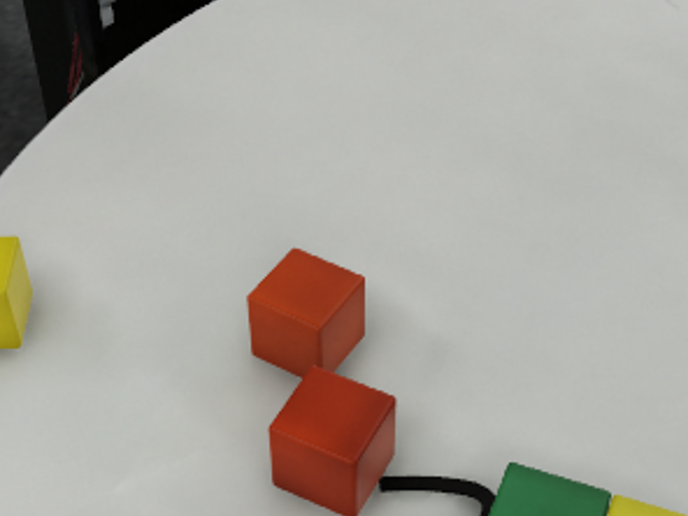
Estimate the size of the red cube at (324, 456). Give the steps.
True size ≈ 6.8 cm
Endpoints: (306, 499), (357, 381)
Apparent size = √((357 - 306)² + (499 - 381)²) = 129 px
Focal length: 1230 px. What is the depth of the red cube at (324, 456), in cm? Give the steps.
Depth = focal length · true size / apparent size = 1230 · 6.8 / 129 = 64.8 cm
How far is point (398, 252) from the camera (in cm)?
77.8
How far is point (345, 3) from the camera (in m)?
0.984
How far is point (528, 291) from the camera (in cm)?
74.5
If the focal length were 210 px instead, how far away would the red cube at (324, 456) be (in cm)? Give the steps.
Depth = focal length · true size / apparent size = 210 · 6.8 / 129 = 11.1 cm
